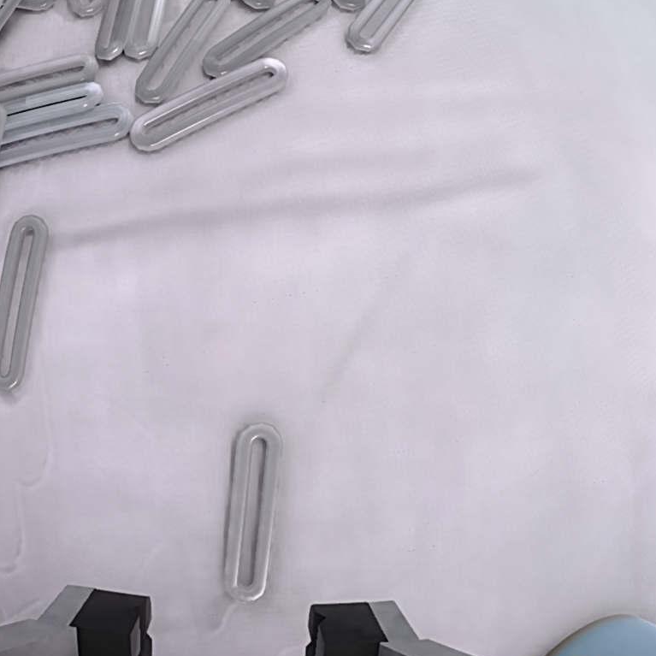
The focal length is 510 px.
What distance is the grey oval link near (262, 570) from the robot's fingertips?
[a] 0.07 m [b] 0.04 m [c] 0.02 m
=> [a]
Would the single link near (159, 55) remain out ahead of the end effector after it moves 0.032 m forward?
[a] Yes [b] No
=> [a]
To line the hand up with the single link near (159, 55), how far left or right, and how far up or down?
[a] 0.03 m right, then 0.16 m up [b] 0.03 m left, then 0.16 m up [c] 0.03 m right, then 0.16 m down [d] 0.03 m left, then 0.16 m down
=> [b]
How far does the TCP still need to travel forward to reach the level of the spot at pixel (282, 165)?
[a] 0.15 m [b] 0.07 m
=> [b]
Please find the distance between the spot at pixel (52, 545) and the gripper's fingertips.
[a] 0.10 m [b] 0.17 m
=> [a]
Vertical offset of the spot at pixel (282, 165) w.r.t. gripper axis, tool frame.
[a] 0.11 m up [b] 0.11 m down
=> [a]
